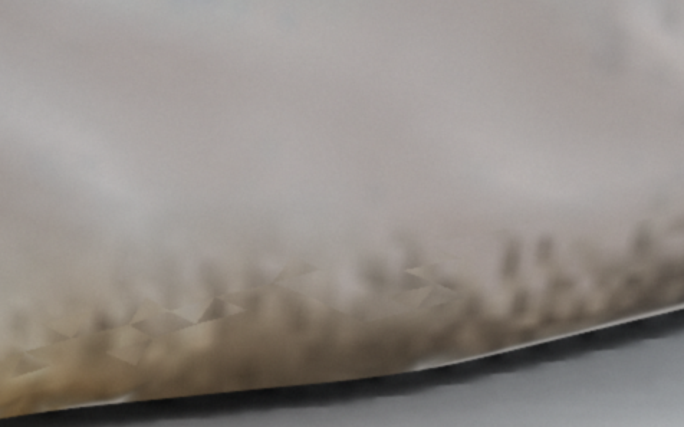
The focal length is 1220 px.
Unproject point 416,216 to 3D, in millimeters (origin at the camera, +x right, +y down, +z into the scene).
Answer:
(10, 0, 172)

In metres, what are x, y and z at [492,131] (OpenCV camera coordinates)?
(0.021, -0.012, 0.172)

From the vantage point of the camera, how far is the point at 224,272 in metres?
0.171

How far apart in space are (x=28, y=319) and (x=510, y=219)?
69 millimetres

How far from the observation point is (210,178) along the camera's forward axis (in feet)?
0.560

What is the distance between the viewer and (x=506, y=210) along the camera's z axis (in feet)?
0.562

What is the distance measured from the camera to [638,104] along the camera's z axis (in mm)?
172

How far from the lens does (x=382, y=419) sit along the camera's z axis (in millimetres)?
188

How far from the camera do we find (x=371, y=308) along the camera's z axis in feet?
0.570

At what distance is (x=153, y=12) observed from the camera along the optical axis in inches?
6.69

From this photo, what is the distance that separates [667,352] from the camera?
196 millimetres

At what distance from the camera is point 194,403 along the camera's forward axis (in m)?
0.189

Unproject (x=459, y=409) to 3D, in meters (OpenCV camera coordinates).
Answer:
(0.018, 0.031, 0.189)

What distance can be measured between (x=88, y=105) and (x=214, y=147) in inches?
0.73
